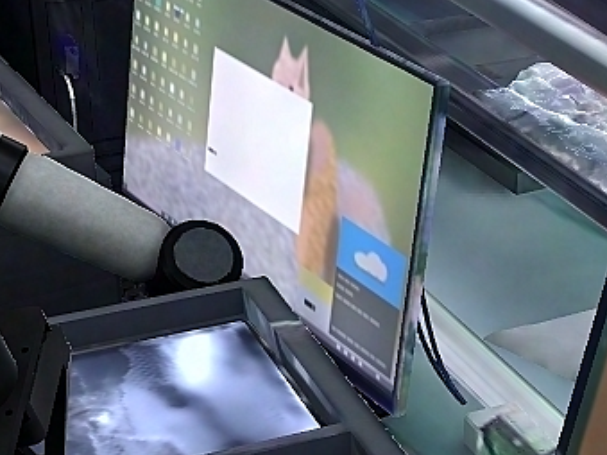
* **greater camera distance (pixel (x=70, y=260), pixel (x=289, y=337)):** Pixel (x=70, y=260).
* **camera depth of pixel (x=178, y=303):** 117 centimeters.
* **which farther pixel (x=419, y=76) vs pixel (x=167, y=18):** Pixel (x=167, y=18).
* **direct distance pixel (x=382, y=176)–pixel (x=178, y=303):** 34 centimeters.
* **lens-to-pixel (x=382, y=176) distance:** 145 centimeters.
